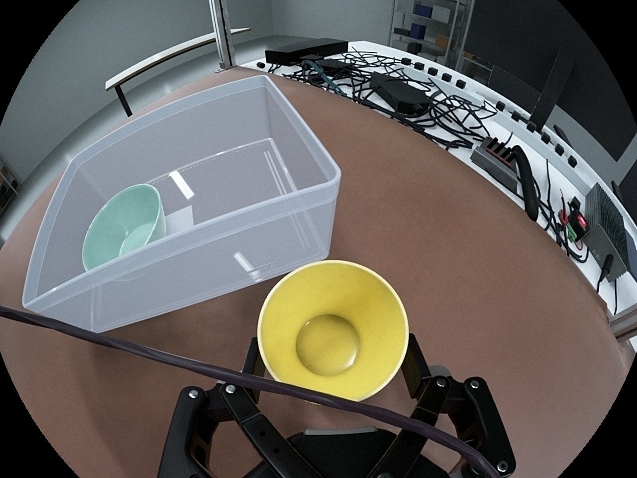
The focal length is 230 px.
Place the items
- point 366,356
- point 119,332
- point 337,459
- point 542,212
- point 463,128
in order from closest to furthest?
point 337,459 → point 366,356 → point 119,332 → point 542,212 → point 463,128

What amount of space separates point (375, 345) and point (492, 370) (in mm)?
144

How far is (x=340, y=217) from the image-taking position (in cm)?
25.2

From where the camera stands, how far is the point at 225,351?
17.6 centimetres

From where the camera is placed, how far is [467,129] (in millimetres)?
373

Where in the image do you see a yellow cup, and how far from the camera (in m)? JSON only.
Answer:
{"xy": [300, 343], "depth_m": 0.179}

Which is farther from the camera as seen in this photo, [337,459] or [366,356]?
[366,356]

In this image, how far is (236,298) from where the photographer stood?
0.203 m

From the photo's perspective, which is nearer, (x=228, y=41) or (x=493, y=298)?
(x=493, y=298)

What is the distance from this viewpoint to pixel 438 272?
216mm

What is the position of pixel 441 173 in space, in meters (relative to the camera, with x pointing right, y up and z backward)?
(0.179, 0.095, -0.296)

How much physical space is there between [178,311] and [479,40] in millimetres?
915

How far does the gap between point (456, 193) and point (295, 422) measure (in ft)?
1.056

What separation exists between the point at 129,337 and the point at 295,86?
0.553 metres

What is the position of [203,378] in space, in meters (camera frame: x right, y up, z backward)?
(-0.101, -0.123, -0.161)

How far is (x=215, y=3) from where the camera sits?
375mm

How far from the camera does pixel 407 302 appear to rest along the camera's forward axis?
0.658ft

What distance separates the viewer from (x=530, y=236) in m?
0.239
